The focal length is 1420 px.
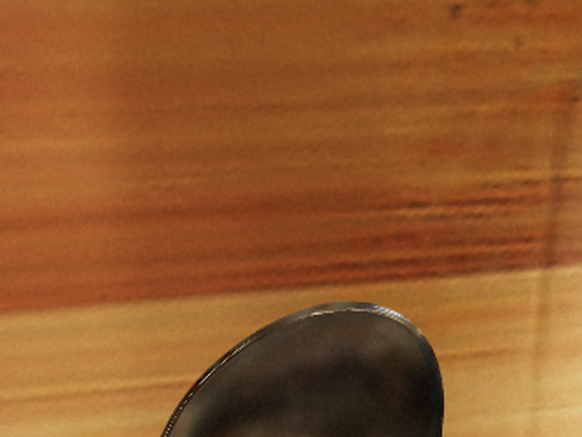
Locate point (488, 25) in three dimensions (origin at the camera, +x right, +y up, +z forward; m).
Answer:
(0.027, 0.027, 0.197)

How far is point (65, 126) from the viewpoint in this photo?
0.596 ft

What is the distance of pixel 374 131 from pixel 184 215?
0.03 metres

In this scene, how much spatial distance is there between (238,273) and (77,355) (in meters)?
0.03

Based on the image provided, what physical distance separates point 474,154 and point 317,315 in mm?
90

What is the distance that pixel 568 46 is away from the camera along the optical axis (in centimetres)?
20.3

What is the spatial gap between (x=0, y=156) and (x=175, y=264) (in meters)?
0.03

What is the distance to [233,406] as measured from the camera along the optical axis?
12.5 cm

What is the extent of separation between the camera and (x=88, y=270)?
0.620 feet

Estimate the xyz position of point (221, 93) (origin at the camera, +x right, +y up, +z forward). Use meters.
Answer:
(-0.009, 0.016, 0.187)

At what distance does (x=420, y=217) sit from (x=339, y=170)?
0.01 meters

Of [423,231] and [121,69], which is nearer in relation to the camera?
[121,69]

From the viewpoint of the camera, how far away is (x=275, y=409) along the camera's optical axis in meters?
0.13

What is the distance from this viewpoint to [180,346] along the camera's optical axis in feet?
0.65

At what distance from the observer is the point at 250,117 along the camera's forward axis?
0.623 feet

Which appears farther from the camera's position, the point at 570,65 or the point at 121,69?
the point at 570,65

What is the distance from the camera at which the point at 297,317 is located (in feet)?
0.39

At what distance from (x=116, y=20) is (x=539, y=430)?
9.3 centimetres

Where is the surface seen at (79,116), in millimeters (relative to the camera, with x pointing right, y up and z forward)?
(-27, 13, 182)

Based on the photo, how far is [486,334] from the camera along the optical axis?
8.40 inches
